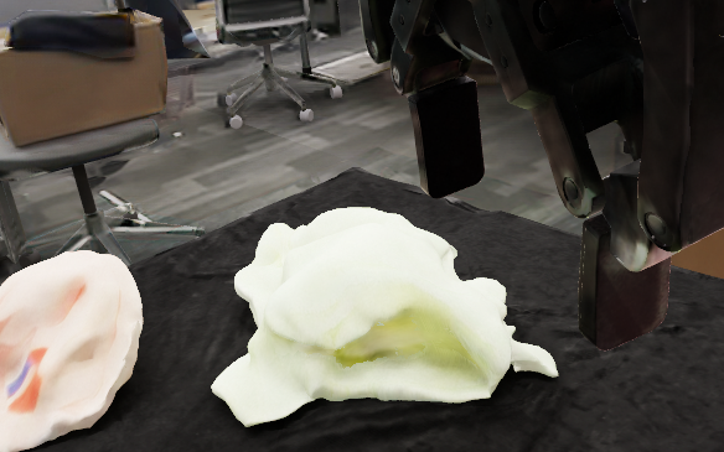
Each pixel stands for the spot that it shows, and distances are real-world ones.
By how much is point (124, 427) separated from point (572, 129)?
0.39 metres

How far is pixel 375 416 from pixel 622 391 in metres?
0.15

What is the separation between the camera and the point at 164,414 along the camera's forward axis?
0.47m

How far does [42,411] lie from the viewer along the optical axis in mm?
451

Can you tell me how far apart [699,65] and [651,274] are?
0.07m

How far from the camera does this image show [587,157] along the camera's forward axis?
0.15 m

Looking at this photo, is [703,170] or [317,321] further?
[317,321]

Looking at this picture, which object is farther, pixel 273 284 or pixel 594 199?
pixel 273 284

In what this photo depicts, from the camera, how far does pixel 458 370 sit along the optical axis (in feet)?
1.52

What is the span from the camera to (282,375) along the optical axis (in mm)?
461

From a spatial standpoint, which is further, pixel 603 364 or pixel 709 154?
pixel 603 364

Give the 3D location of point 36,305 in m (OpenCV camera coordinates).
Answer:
(-0.194, 0.047, 0.451)

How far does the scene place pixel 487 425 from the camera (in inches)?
17.11

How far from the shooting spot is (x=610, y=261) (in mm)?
173

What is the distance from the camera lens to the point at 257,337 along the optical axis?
0.47m

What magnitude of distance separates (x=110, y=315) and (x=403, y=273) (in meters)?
0.18

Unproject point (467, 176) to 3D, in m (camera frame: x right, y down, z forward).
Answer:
(0.036, -0.017, 0.256)

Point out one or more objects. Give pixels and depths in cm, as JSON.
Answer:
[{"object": "pale green cloth", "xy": [324, 299], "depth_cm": 44.3}]
